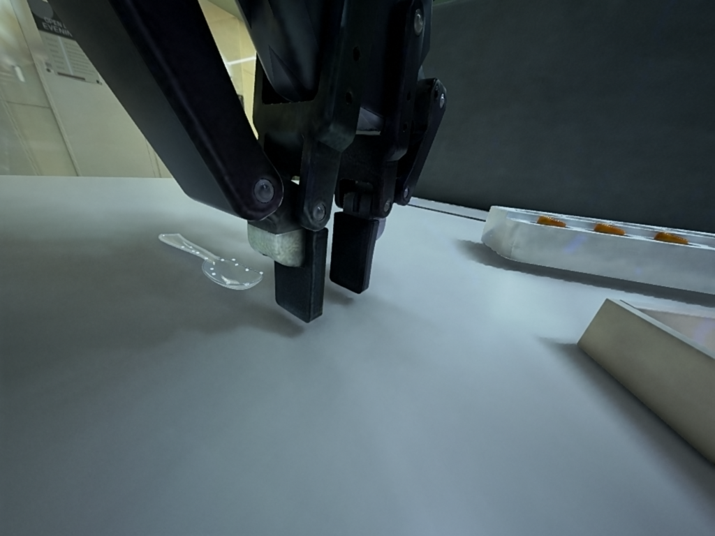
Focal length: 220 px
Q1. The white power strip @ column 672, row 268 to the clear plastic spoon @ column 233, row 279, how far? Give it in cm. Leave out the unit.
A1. 31.1

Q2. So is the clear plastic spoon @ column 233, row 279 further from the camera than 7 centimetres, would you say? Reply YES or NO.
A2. YES

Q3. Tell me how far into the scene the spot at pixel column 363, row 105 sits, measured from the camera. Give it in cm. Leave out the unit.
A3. 7.1

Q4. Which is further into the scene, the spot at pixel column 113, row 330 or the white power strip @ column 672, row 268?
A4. white power strip @ column 672, row 268

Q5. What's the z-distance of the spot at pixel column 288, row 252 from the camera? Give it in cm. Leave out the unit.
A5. 7.0

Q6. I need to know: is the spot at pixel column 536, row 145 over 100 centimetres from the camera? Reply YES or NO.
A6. NO

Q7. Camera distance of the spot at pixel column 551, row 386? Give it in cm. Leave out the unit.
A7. 8.5

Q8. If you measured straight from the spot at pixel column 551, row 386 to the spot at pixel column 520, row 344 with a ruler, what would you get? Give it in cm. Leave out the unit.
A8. 2.2

